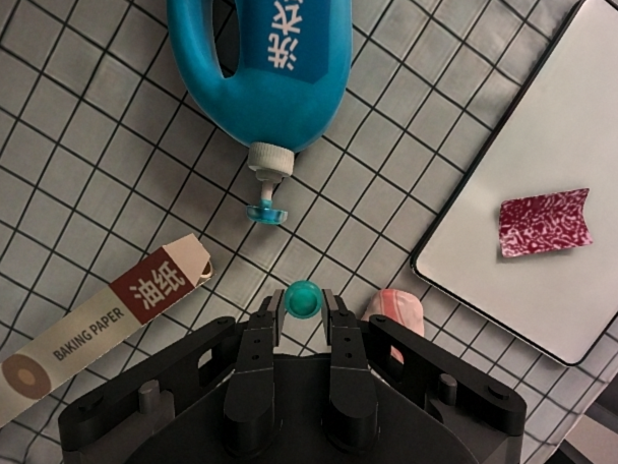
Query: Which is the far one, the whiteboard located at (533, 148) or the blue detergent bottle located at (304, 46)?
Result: The whiteboard.
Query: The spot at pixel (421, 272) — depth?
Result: 7.9 inches.
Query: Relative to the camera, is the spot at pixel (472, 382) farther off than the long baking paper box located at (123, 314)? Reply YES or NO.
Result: NO.
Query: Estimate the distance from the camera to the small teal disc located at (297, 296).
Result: 5.6 inches.
